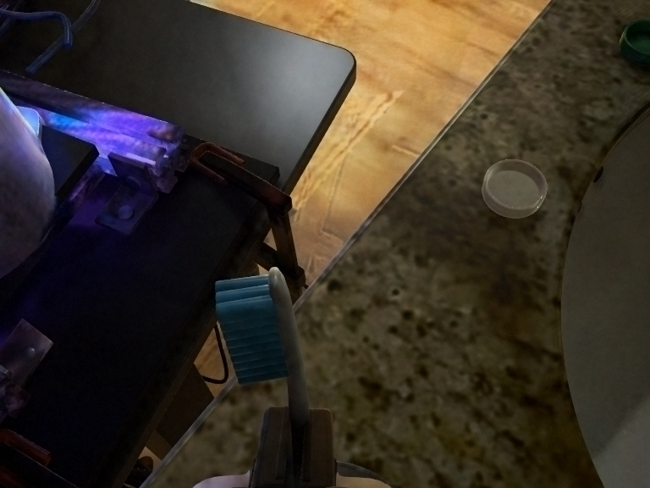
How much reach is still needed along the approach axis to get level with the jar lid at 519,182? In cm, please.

25.0 cm.

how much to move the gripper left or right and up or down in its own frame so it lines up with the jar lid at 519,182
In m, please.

0.123 m right; 0.038 m up.

